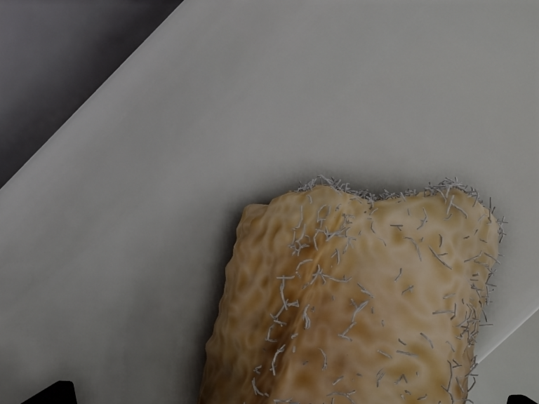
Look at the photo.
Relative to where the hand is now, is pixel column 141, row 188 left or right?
left
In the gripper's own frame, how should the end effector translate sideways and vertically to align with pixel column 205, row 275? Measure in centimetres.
2.1 left and 1.7 up
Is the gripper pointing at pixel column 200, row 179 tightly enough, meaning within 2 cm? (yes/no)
No.
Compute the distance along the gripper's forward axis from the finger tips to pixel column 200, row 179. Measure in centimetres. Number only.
3.5
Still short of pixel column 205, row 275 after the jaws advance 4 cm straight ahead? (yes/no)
No.
